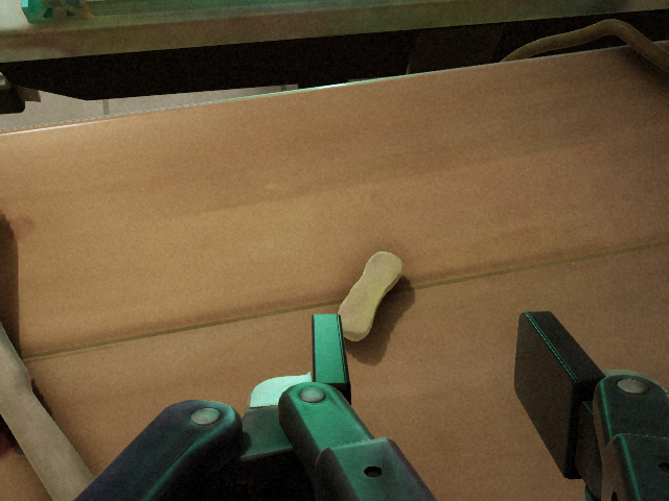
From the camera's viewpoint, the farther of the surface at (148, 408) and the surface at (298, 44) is the surface at (298, 44).
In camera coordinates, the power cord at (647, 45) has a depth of 26.9 centimetres.
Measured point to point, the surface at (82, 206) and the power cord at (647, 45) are 21.2 centimetres apart.
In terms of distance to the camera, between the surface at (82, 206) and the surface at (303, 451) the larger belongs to the surface at (82, 206).
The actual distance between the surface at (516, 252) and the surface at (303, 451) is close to 15.2 centimetres.
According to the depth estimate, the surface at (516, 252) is 24.5 centimetres from the camera.
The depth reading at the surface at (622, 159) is 26.0 centimetres.
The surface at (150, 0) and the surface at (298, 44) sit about 10.3 centimetres from each other.
